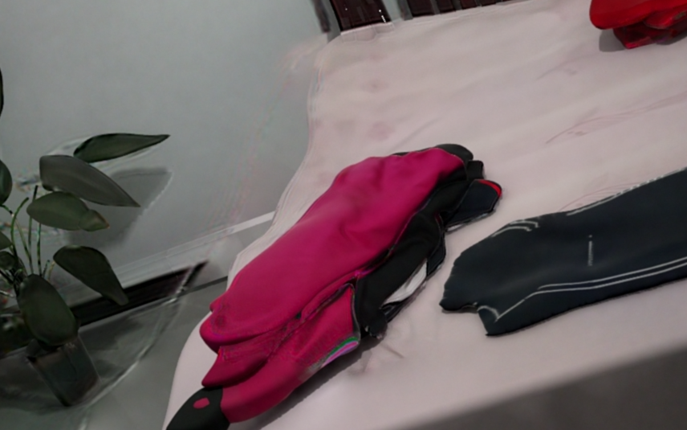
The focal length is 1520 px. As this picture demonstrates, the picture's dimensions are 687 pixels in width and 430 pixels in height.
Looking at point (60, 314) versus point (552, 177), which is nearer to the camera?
point (552, 177)

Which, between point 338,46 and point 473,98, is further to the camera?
point 338,46

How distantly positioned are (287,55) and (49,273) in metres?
0.768

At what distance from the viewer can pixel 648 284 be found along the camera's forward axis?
6.651ft

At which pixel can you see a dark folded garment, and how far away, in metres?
(534, 252), 2.222 metres

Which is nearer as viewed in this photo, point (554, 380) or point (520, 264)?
point (554, 380)

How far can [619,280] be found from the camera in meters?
2.059

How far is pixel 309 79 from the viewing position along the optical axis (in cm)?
366.1

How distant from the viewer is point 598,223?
2209 mm

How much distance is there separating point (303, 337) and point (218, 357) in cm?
12.6

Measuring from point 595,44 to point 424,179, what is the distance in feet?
2.046

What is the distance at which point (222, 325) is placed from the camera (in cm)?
222.1

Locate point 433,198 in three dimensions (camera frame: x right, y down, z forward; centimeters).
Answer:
(14.3, -2.5, 240.8)

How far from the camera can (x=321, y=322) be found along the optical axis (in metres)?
2.186

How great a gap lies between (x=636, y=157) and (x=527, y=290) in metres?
0.378

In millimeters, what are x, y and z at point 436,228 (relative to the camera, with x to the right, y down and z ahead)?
(146, 21, 2377)

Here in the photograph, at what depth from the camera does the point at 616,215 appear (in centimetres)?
220.6

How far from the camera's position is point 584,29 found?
296.0cm
